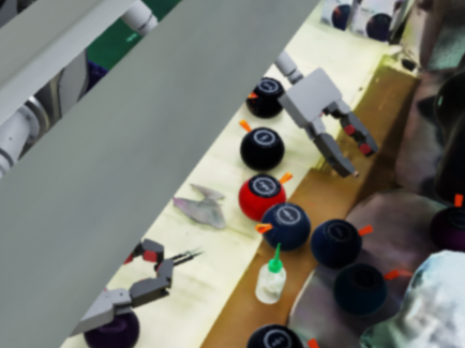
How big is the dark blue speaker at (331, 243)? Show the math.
Real size ≈ 12.7 cm
Opposite edges: (310, 239), (360, 249)
Apparent size = √((360 − 310)² + (249 − 239)²) = 51 px
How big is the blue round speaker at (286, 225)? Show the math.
Real size ≈ 12.8 cm
Opposite edges: (265, 242), (305, 212)
Apparent size = √((305 − 265)² + (242 − 212)²) = 50 px
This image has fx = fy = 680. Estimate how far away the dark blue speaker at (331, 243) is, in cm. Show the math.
Depth = focal length × real size ÷ apparent size = 680 × 12.7 ÷ 51 = 169.3 cm
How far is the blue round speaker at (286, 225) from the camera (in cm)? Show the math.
Depth = focal length × real size ÷ apparent size = 680 × 12.8 ÷ 50 = 174.1 cm
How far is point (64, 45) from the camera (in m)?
0.787
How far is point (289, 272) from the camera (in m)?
1.773
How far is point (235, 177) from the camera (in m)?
2.010
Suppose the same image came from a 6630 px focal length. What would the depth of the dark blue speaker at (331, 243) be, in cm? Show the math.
Depth = focal length × real size ÷ apparent size = 6630 × 12.7 ÷ 51 = 1651.0 cm
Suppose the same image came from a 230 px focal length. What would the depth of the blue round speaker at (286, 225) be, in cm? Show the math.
Depth = focal length × real size ÷ apparent size = 230 × 12.8 ÷ 50 = 58.9 cm
